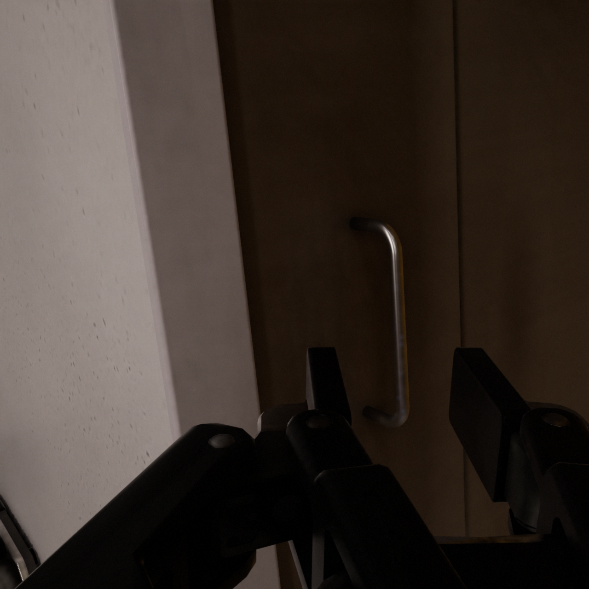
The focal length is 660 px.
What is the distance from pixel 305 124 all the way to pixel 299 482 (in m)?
0.20

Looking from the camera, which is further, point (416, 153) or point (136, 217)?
point (416, 153)

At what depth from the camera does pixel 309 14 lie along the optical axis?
28.1cm

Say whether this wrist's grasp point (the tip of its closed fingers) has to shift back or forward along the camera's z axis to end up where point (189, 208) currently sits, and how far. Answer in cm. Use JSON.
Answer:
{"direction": "forward", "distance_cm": 5.7}

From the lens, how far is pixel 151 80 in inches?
8.37

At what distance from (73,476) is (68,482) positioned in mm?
18

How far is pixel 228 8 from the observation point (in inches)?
10.14

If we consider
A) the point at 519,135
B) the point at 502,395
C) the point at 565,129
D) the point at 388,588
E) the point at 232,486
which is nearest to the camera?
the point at 388,588

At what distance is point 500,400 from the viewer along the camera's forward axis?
0.456ft

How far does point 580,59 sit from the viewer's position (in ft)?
1.35

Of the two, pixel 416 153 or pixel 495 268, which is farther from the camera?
pixel 495 268

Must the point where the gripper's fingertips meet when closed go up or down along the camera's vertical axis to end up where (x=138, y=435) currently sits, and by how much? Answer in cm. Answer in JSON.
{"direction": "down", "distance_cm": 3.6}

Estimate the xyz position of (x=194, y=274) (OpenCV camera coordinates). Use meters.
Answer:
(-0.036, -0.007, 0.234)

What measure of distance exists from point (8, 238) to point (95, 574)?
1.058 ft

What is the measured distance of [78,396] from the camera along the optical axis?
334mm

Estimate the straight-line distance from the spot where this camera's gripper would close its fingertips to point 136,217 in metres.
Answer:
0.11

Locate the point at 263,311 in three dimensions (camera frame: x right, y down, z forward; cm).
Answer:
(-1.4, 0.7, 29.3)

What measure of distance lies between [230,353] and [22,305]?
0.622ft

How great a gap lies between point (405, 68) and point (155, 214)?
0.538 feet

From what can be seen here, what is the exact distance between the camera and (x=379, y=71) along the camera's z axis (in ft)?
1.02

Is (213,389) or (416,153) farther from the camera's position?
(416,153)

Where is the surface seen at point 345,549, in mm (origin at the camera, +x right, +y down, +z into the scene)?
(7, 34, 88)

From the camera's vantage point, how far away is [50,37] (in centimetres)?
24.6

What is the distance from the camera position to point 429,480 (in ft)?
1.27

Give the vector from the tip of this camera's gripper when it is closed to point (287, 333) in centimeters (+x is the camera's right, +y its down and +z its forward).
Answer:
(-2.8, -0.5, 13.1)

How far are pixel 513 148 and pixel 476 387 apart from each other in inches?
10.79

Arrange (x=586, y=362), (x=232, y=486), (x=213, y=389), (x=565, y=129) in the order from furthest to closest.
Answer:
(x=586, y=362) > (x=565, y=129) > (x=213, y=389) > (x=232, y=486)
